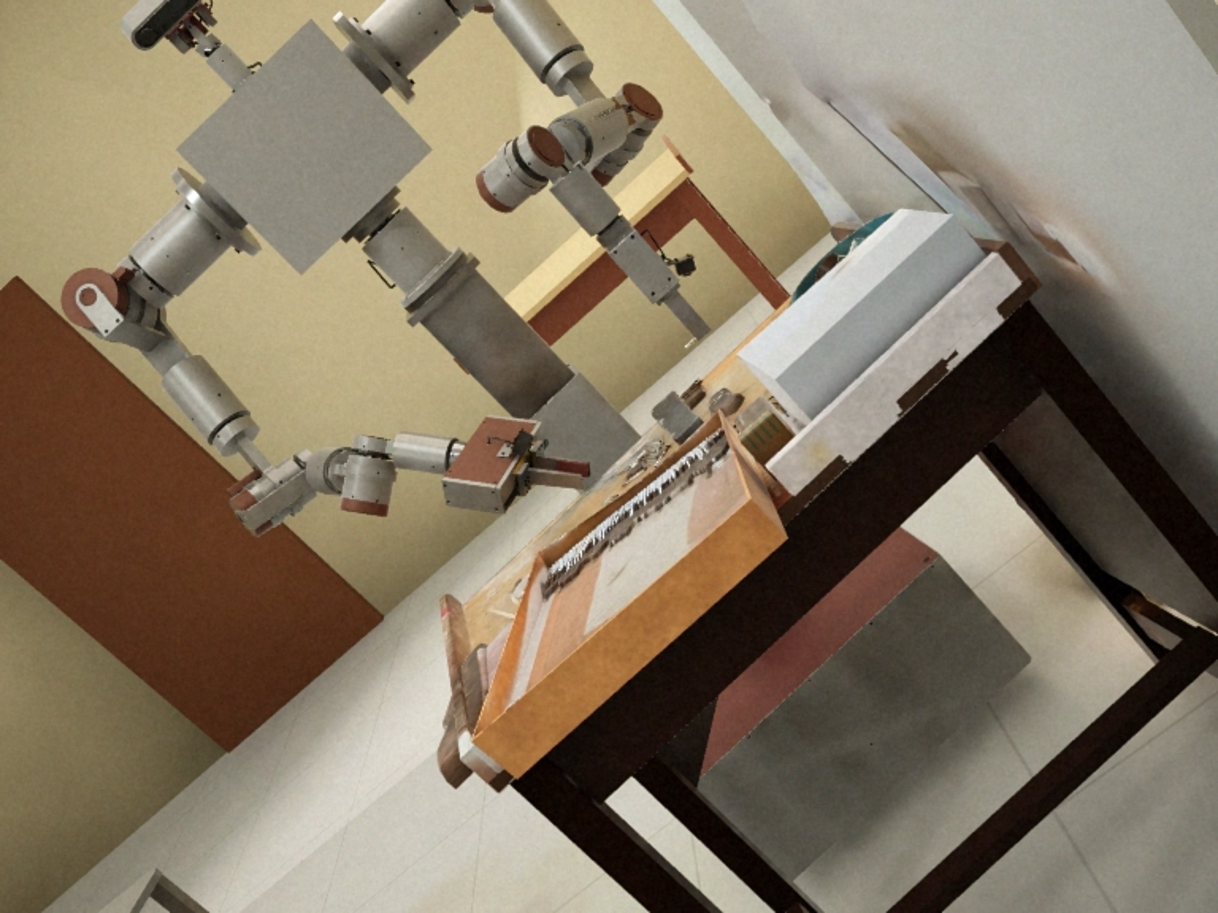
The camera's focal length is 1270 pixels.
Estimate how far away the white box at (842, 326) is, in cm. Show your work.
Actual size ≈ 24.8 cm
Opposite edges: (769, 391), (959, 223)
Size in the image = √((959 - 769)² + (391 - 223)²) = 254 px
Depth = focal length × actual size / size in the image = 1270 × 24.8 / 254 = 124.0 cm
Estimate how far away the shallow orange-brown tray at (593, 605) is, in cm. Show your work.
Actual size ≈ 36.5 cm
Opposite edges: (483, 704), (755, 463)
Size in the image = √((755 - 483)² + (704 - 463)²) = 363 px
Depth = focal length × actual size / size in the image = 1270 × 36.5 / 363 = 127.7 cm
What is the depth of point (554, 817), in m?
1.303
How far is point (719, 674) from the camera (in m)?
1.314
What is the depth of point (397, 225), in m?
2.005
